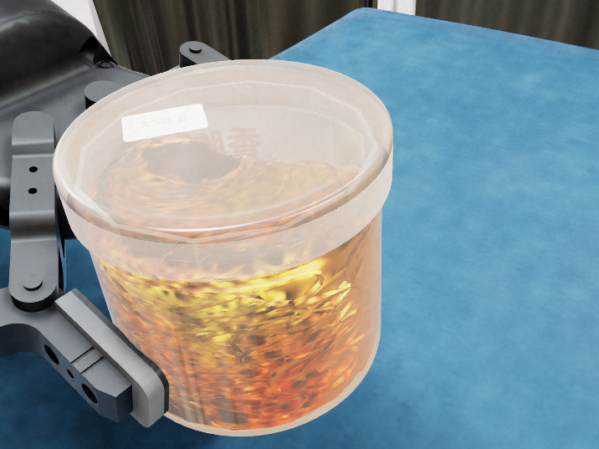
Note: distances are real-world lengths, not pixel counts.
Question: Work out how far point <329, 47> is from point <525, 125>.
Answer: In the real scene, point <329, 47> and point <525, 125> are separated by 7.4 inches, point to point.

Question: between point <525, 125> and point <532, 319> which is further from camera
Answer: Depth comparison of point <525, 125> and point <532, 319>: the farther is point <525, 125>.

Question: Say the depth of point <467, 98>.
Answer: From the lens, point <467, 98> is about 19.1 inches away.

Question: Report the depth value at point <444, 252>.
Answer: Point <444, 252> has a depth from the camera of 14.0 inches.

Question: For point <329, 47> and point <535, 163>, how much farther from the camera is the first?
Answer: With point <535, 163> set to zero depth, point <329, 47> sits at 6.0 inches.

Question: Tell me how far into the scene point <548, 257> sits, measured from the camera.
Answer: Seen from the camera, point <548, 257> lies at a depth of 13.7 inches.

